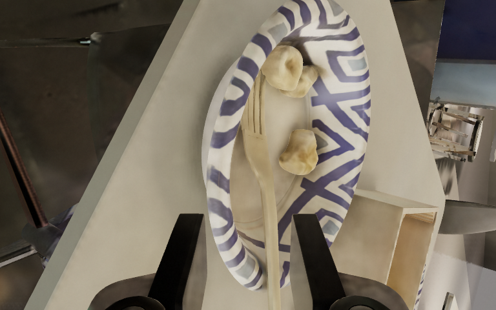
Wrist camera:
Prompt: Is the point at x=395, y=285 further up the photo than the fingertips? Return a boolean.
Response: False

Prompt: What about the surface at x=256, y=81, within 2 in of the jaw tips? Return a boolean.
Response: False

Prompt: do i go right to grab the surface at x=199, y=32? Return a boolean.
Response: False

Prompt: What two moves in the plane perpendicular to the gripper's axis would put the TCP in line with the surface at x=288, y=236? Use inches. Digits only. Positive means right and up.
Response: [1.0, -2.3]

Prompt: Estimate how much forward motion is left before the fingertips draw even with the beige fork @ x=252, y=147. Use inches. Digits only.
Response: 3.4

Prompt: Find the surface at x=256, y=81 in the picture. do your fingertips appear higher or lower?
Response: Lower

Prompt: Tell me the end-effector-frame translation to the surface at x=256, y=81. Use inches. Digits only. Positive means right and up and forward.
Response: [0.2, 1.3, 4.2]

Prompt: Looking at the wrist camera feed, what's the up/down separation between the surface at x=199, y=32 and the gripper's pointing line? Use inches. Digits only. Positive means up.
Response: 2.3

